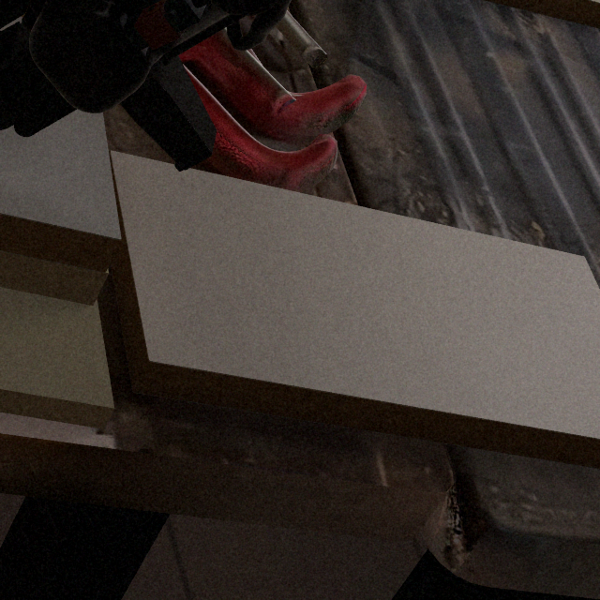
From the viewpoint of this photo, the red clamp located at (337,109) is 81.1 centimeters away.
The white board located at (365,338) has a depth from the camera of 69.5 centimeters.
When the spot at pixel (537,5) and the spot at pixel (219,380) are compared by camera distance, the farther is the spot at pixel (537,5).
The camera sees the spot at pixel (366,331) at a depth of 69.9 centimeters.
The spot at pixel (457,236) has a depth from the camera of 77.9 centimeters.
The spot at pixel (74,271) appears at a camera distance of 63.5 centimeters.
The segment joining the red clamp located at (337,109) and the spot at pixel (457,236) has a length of 8.6 centimeters.
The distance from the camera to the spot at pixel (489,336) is 73.3 centimeters.
